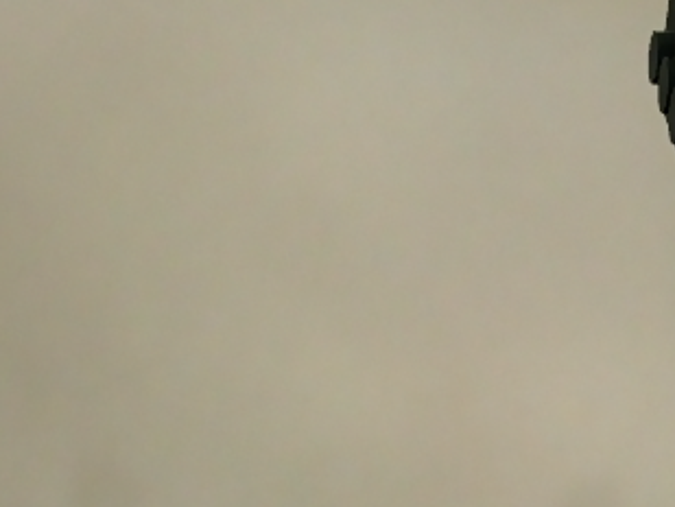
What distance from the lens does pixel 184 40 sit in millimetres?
196

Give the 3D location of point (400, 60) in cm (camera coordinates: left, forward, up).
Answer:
(-0.7, 19.7, 2.1)

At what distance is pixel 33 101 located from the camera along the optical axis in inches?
7.64

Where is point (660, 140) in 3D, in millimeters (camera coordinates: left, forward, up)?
(-36, 196, 13)

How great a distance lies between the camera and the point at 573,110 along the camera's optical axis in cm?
19.6

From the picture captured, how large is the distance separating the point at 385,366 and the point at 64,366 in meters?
0.034

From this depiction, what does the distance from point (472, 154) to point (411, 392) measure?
0.089ft

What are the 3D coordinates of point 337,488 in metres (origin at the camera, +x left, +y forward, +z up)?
(0.000, 0.188, -0.025)

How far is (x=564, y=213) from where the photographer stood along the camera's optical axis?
0.194m

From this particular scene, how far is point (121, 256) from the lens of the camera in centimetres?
19.1

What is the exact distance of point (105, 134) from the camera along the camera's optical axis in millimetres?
194

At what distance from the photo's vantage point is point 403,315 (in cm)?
19.1

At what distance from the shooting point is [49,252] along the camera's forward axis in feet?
0.627

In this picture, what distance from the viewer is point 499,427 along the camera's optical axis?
19.0 cm

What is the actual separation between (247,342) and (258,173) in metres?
0.018
